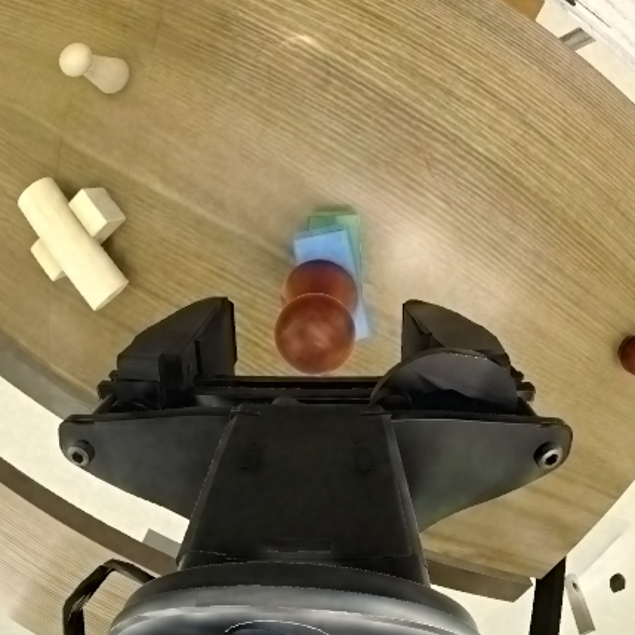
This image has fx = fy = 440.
For this image, determine the depth of the plain cylinder @ <40, 206>. Use centimeters. -> 23.0 centimeters or so.
Depth to the plain block @ <104, 213>, please. Use centimeters. -> Depth: 24.8 centimeters.
Estimate how far from the lens the red pawn @ <321, 290> is. Use centimeters. -> Somewhere near 19.5 centimeters.
What's the depth to pixel <213, 15>? Use centimeters. -> The depth is 23.2 centimeters.
